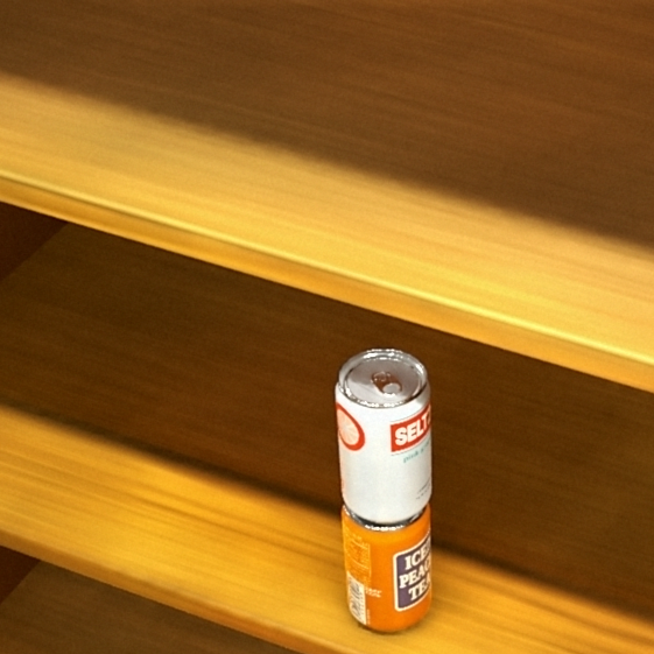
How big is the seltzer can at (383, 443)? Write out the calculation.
True size ≈ 11.3 cm
Opposite edges: (381, 348), (385, 524)
Size in the image = √((385 - 381)² + (524 - 348)²) = 176 px
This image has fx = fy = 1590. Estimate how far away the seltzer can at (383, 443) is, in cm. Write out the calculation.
Depth = focal length · true size / size in the image = 1590 · 11.3 / 176 = 102.1 cm
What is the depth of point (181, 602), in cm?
112.0
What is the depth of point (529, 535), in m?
1.17
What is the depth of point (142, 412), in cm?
124.7
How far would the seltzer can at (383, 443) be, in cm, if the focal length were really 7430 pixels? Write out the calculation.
Depth = focal length · true size / size in the image = 7430 · 11.3 / 176 = 477.0 cm
